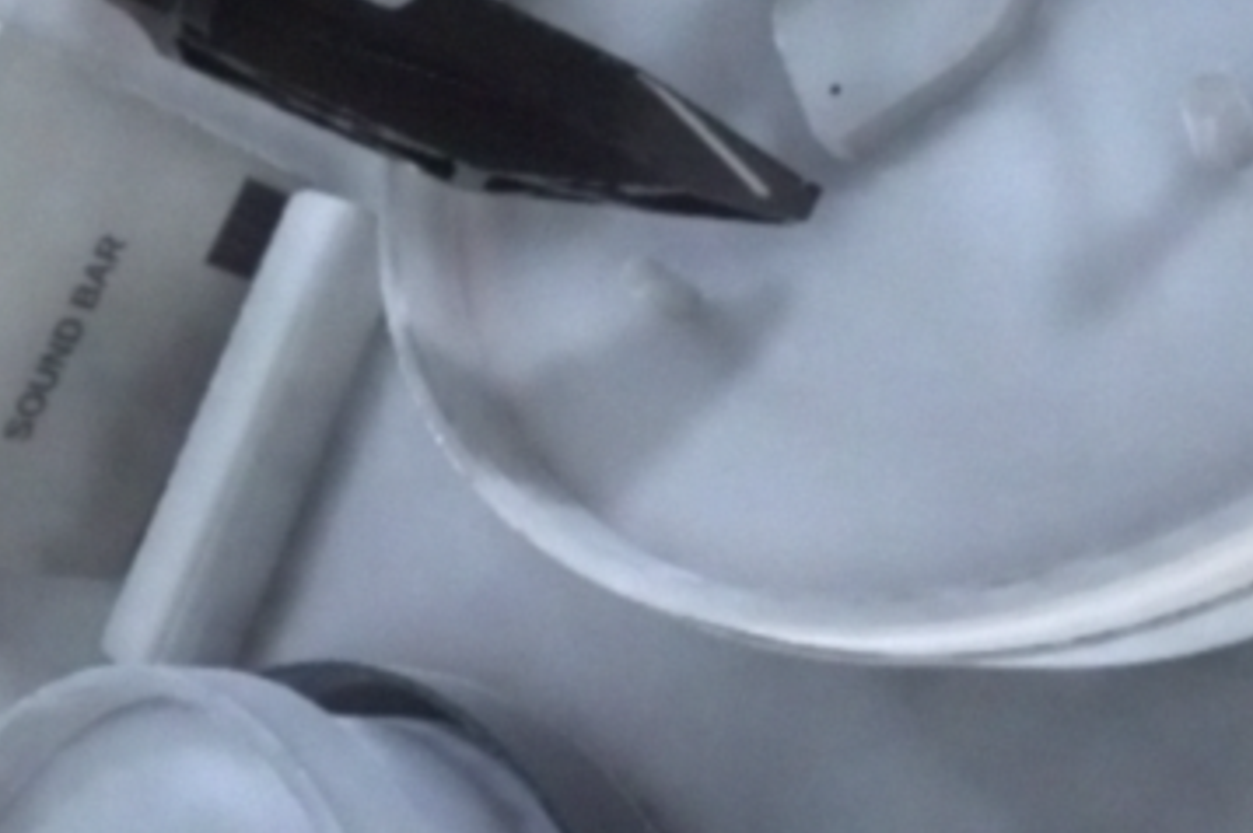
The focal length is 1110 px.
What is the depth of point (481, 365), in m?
0.174
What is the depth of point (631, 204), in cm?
13.8
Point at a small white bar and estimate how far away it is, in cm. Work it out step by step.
Location: (288, 365)
Opposite edges: (196, 416), (314, 467)
Apparent size = sqrt((314 - 196)^2 + (467 - 416)^2) = 129 px
Real size ≈ 3.4 cm
Distance from the camera = focal length * real size / apparent size = 1110 * 3.4 / 129 = 29.3 cm
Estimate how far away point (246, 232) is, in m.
0.329
